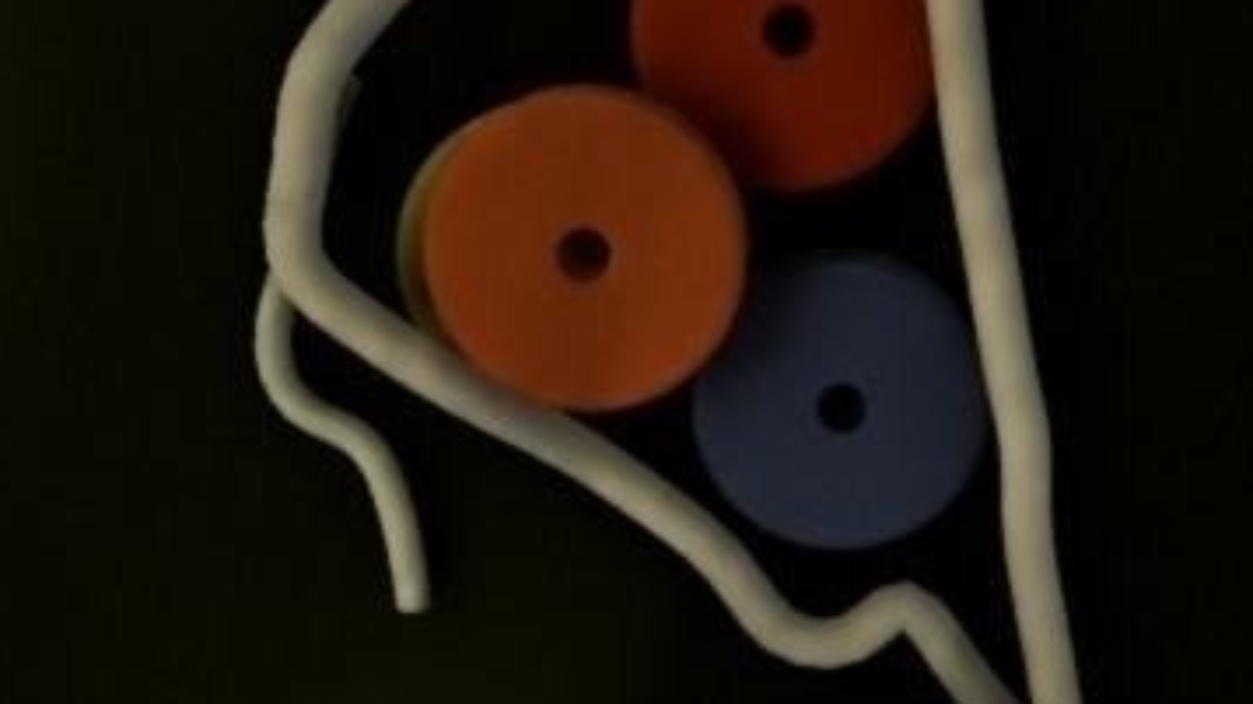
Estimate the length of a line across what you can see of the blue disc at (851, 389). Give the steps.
Real span ≈ 3.7 cm
Endpoints: (773, 531), (919, 269)
Apparent span = √((919 - 773)² + (531 - 269)²) = 300 px
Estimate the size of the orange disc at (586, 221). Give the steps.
Real span ≈ 3.7 cm
Endpoints: (586, 84), (586, 413)
Apparent span = 413 - 84 = 329 px
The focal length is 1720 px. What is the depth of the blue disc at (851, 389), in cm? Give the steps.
Depth = focal length · real span / apparent span = 1720 · 3.7 / 300 = 21.2 cm
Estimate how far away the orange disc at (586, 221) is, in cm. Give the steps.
Depth = focal length · real span / apparent span = 1720 · 3.7 / 329 = 19.3 cm
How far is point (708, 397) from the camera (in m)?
0.210
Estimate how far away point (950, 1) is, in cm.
19.0
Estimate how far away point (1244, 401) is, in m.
0.222
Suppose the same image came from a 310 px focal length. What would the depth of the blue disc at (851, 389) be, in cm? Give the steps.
Depth = focal length · real span / apparent span = 310 · 3.7 / 300 = 3.8 cm
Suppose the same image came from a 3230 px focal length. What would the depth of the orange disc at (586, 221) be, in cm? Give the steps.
Depth = focal length · real span / apparent span = 3230 · 3.7 / 329 = 36.3 cm
